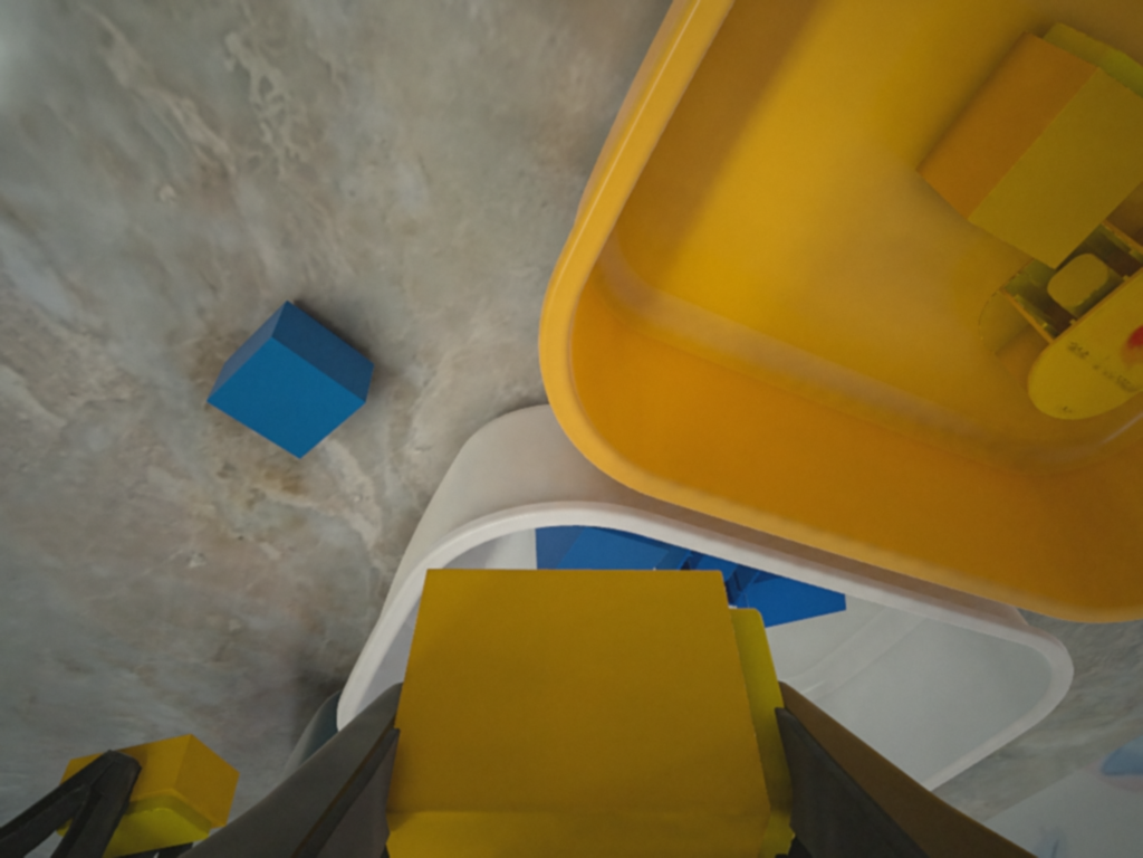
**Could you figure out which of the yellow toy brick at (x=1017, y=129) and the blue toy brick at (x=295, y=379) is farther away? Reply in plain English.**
From the camera's viewpoint, the farther of the yellow toy brick at (x=1017, y=129) and the blue toy brick at (x=295, y=379) is the blue toy brick.

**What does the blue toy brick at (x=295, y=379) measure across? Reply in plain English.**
The blue toy brick at (x=295, y=379) is approximately 4 centimetres in width.

